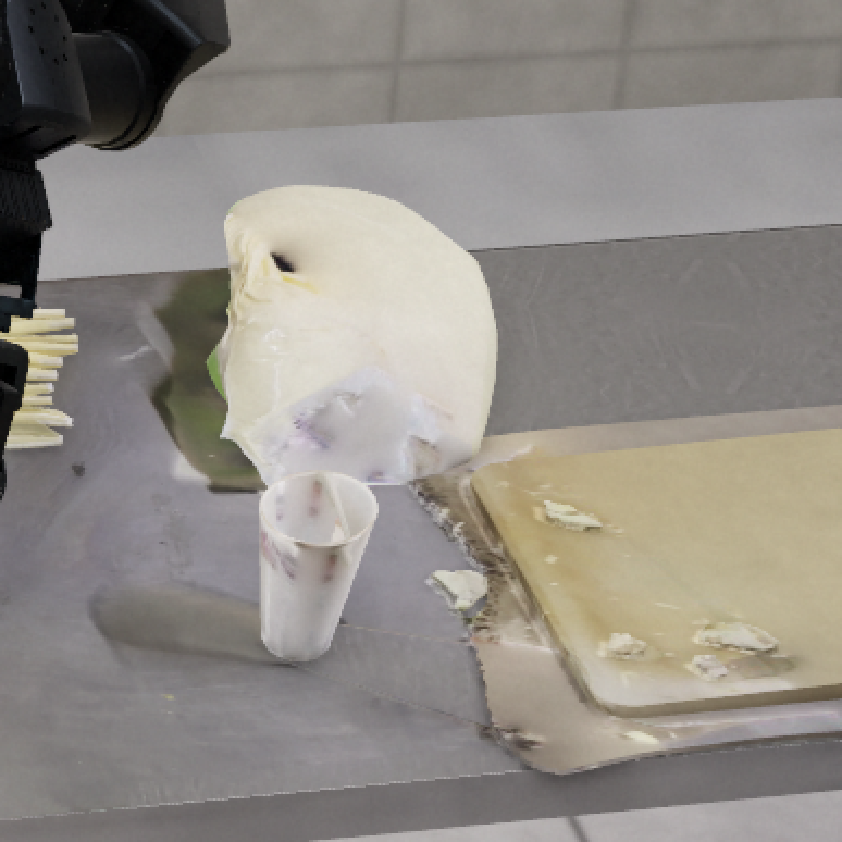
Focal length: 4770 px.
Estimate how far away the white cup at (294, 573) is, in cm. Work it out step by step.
Real size ≈ 12.3 cm
Opposite edges: (268, 648), (331, 472)
Size in the image = √((331 - 268)² + (648 - 472)²) = 187 px
Distance from the camera = focal length × real size / size in the image = 4770 × 12.3 / 187 = 313.7 cm
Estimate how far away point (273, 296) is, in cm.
341.1
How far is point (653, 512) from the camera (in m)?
3.31
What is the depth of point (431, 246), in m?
3.50
